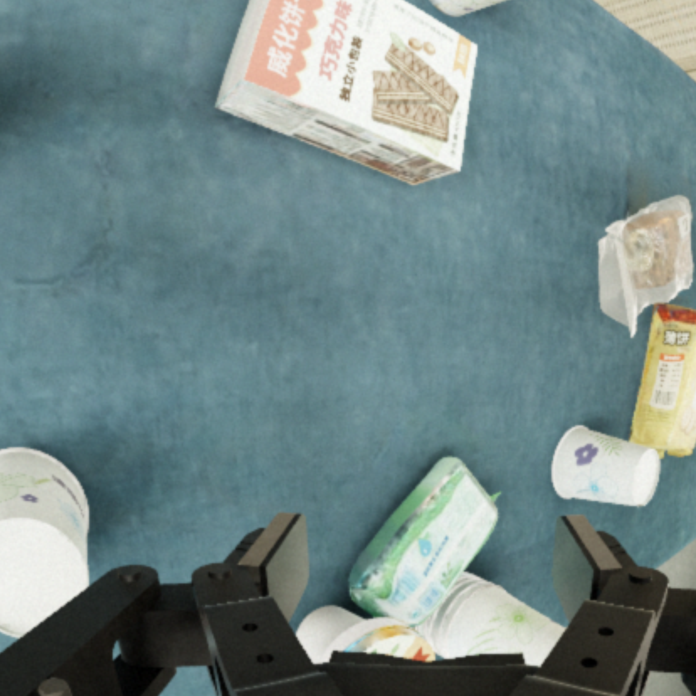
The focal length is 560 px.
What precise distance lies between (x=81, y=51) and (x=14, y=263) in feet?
0.390

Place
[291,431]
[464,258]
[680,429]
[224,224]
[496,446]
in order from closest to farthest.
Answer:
[224,224] < [291,431] < [464,258] < [496,446] < [680,429]

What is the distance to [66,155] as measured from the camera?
256mm

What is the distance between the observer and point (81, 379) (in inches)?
10.58

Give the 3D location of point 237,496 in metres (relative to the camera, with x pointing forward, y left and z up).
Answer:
(0.319, 0.067, -0.088)

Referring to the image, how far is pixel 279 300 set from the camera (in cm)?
32.9

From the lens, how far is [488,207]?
1.372 feet

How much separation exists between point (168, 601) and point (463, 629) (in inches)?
12.74

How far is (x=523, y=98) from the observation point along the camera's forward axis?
0.437 metres

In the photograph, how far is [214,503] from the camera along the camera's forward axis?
1.021ft

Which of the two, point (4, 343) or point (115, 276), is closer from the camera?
point (4, 343)

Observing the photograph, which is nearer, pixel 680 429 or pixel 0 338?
pixel 0 338

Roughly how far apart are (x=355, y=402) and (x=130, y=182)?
19.4 cm

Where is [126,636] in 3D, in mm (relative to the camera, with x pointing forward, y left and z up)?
(98, 47, -58)

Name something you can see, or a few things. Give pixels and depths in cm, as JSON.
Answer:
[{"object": "bagged bread", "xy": [632, 278], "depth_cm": 47.3}, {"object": "yellow snack package", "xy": [661, 395], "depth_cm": 53.6}, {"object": "green wet wipes pack", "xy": [429, 548], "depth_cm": 35.7}]

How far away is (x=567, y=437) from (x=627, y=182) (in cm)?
29.1

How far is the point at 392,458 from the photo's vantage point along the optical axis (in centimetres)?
38.0

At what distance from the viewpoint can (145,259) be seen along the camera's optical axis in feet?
0.932
